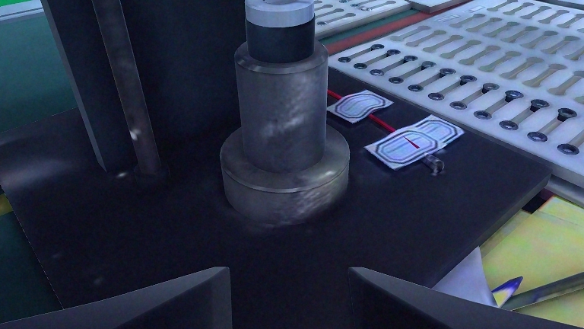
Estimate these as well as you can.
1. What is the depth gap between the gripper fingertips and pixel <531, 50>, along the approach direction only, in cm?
27.0
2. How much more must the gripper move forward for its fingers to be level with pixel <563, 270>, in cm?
9.3
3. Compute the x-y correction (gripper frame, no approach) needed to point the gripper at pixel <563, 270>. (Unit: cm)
10.9 to the right, then 4.2 down
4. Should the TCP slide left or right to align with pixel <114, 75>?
left
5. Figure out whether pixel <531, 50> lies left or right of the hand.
right
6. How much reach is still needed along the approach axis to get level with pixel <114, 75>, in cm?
11.2
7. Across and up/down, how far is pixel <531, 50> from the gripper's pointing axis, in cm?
17.7 to the right, then 4.4 up
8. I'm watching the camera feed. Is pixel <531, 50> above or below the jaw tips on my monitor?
above
